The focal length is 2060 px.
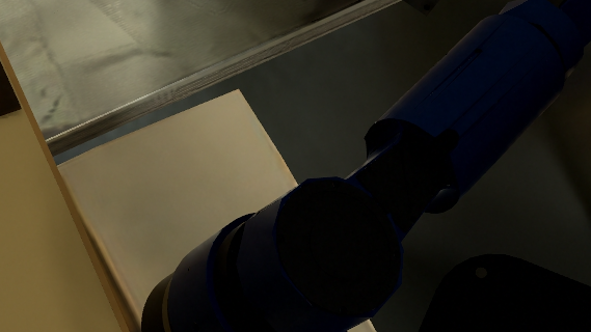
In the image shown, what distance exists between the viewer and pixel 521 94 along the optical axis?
3.564 feet

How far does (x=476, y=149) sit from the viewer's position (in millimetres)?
1060

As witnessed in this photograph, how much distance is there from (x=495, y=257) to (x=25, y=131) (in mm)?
976

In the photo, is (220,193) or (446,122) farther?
(220,193)

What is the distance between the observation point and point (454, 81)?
107.3 cm

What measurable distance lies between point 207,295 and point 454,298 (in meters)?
1.121

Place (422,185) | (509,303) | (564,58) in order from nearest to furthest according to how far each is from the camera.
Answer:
1. (422,185)
2. (564,58)
3. (509,303)

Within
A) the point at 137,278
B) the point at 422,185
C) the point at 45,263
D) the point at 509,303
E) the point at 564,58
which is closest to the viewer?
the point at 422,185

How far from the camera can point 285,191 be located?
1498 mm

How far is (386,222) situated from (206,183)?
497 mm

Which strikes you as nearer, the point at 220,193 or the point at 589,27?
the point at 589,27

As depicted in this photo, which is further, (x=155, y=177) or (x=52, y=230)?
(x=155, y=177)

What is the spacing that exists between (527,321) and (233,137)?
2.268ft

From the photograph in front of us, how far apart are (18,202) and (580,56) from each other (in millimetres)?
352

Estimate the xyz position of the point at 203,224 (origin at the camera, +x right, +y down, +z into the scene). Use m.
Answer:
(-0.067, 0.042, 1.494)

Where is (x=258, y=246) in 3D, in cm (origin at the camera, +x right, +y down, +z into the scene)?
(-1.8, 3.9, 100.1)

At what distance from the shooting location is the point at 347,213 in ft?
3.334

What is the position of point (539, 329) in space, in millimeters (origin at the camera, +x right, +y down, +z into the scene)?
(251, 168, 2124)

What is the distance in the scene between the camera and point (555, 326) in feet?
6.976

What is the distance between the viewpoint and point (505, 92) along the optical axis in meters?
1.079

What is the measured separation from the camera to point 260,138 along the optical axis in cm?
152.1

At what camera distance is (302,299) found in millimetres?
987
